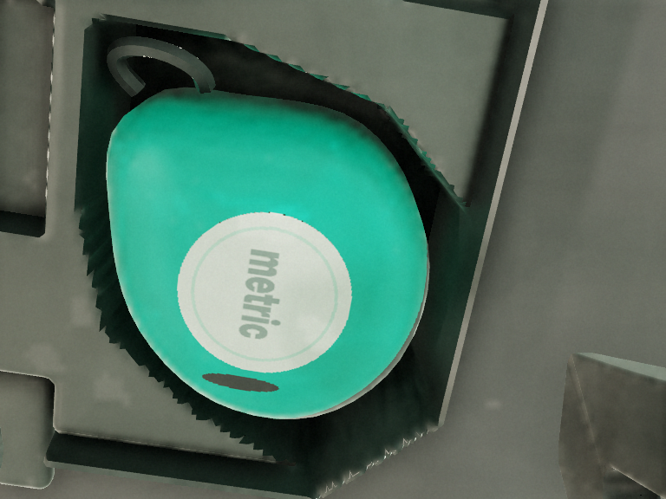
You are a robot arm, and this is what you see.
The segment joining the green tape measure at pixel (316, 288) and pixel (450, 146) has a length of 34mm.
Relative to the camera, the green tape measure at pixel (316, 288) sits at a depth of 136mm.
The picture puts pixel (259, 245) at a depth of 133mm.
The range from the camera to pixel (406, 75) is 134mm.
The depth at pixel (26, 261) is 145mm.
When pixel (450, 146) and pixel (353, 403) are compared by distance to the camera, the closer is pixel (450, 146).
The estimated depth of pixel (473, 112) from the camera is 136mm.
